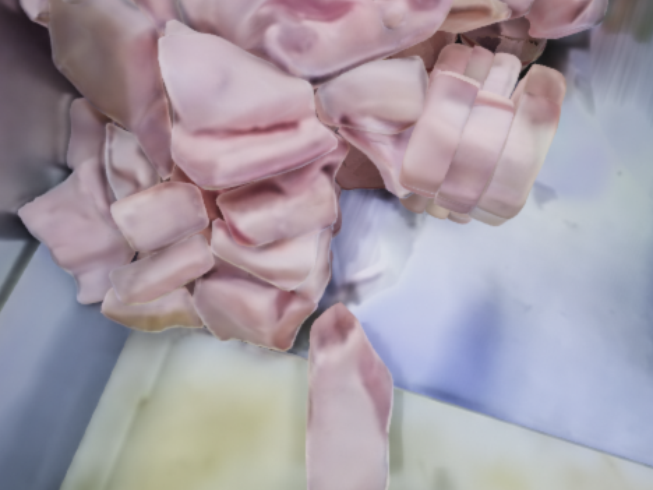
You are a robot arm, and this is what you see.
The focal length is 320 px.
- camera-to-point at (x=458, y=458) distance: 14.4 centimetres
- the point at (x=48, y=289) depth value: 21.1 centimetres
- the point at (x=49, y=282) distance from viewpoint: 21.2 centimetres
